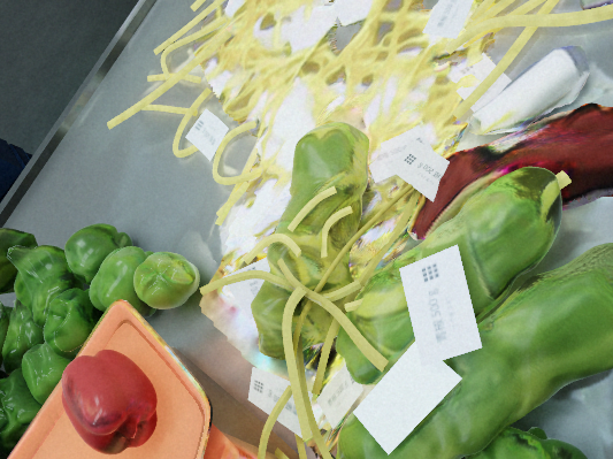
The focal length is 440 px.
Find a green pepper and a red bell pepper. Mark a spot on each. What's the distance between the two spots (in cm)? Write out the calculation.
Green pepper: pixel (176, 273), depth: about 51.0 cm
Red bell pepper: pixel (92, 387), depth: about 35.9 cm
Difference in the image plane: about 7.8 cm
Depth difference = 51.0 - 35.9 = 15.1 cm
Total distance = sqrt(difference in the image plane^2 + depth difference^2) = sqrt(7.8^2 + 15.1^2) = 17.0 cm
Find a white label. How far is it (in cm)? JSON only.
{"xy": [429, 165], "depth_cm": 44.7}
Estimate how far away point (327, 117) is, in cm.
54.5
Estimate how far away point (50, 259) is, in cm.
63.7
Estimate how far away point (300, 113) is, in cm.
58.7
